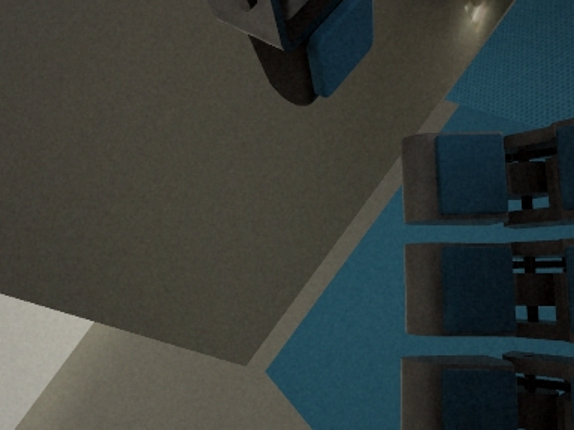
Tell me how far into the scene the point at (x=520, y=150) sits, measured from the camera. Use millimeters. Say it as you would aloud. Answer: one hundred thirty-one millimetres
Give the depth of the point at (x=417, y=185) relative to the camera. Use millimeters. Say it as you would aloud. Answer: one hundred twenty-six millimetres
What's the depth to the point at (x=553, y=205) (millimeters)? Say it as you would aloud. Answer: one hundred twenty-three millimetres
